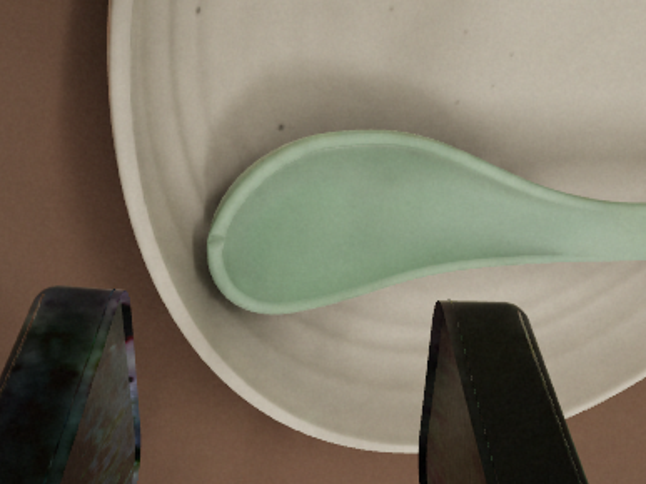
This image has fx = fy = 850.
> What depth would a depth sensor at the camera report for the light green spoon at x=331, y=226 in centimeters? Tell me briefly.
Around 16.8 centimetres.
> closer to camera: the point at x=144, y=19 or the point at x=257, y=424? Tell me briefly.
Closer: the point at x=144, y=19
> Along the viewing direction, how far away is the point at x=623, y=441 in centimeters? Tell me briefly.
The depth is 30.2 centimetres.
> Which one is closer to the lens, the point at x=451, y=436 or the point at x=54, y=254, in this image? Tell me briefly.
Should be the point at x=451, y=436.
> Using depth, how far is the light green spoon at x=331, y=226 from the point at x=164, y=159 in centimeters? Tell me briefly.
Close to 4.2 centimetres.
